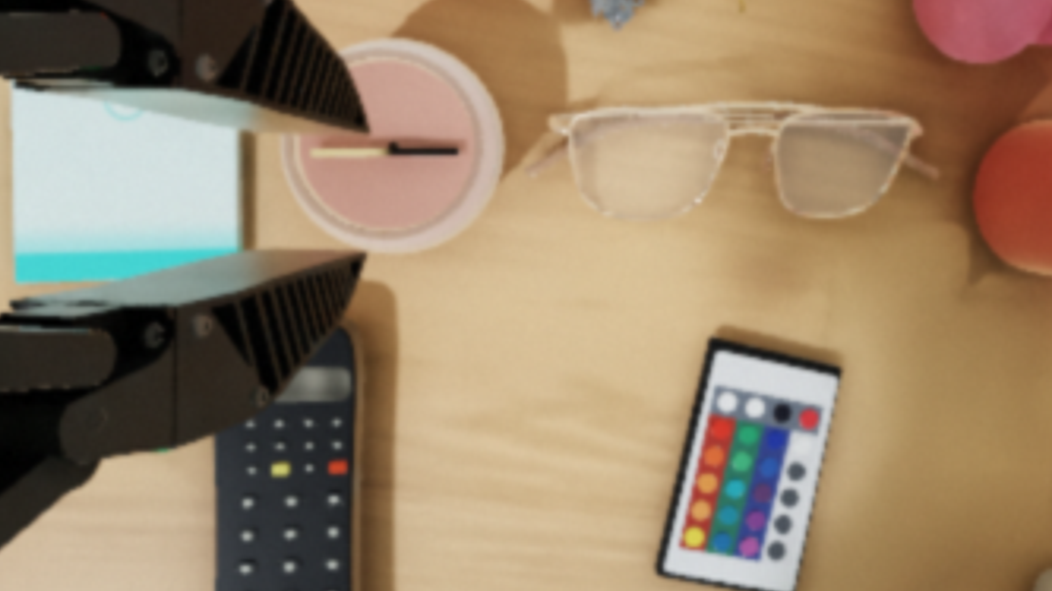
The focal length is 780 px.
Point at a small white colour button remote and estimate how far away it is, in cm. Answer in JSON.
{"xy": [750, 542], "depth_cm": 29.9}
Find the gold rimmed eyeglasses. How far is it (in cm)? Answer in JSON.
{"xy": [623, 159], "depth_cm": 28.2}
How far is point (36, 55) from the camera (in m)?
0.09
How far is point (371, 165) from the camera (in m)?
0.25
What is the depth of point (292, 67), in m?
0.15
